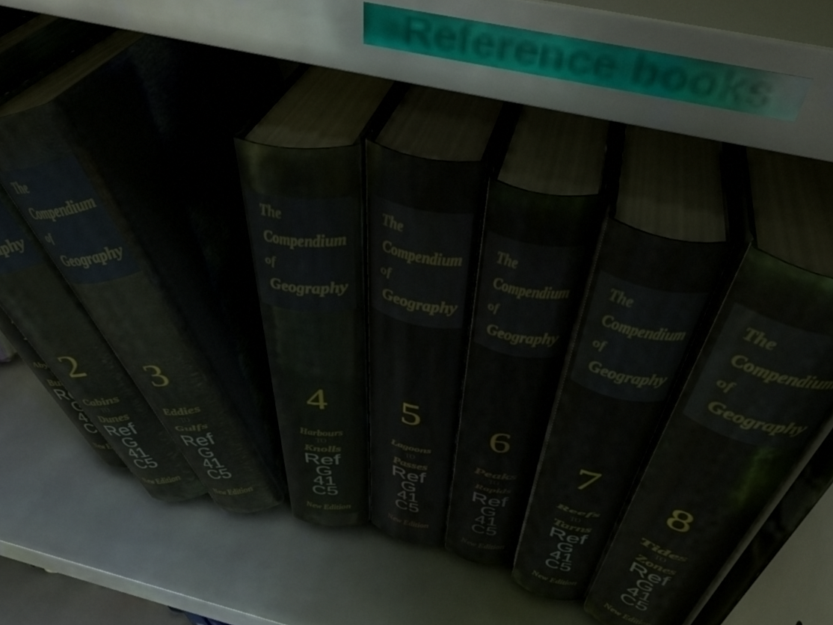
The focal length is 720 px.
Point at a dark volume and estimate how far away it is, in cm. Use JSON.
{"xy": [500, 445], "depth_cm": 38.4}
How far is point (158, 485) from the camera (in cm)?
47.3
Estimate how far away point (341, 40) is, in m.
0.181
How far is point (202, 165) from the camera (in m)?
0.406
